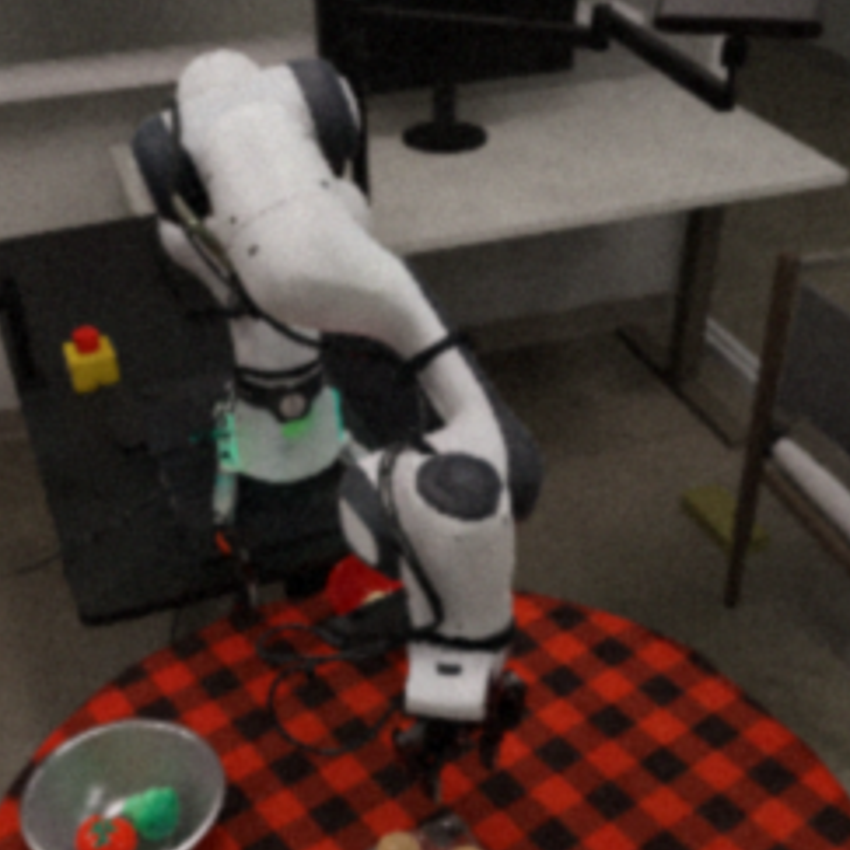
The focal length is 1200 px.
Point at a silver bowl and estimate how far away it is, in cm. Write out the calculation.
Pixel: (152, 746)
Endpoints: (21, 802), (223, 802)
Span in the image = 223 - 21 = 202 px
True span ≈ 19.9 cm
Distance = focal length × true span / span in the image = 1200 × 19.9 / 202 = 118.2 cm
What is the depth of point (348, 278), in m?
1.003
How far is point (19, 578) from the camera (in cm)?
273.1
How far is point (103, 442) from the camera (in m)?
1.784
